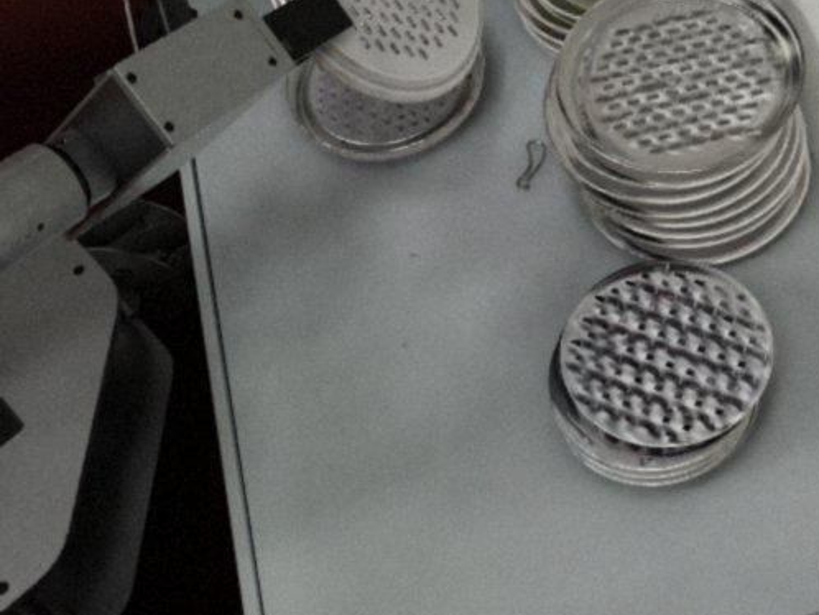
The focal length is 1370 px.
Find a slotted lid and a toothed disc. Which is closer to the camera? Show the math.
Slotted lid: pixel (574, 89), depth: about 85.5 cm
Toothed disc: pixel (711, 362), depth: about 76.8 cm
Compare the depths: 76.8 < 85.5
Closer to the camera: toothed disc
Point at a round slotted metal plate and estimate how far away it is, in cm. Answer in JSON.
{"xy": [392, 74], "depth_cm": 78.3}
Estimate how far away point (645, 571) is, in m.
0.783
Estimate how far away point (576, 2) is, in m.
0.927
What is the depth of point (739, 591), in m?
0.769
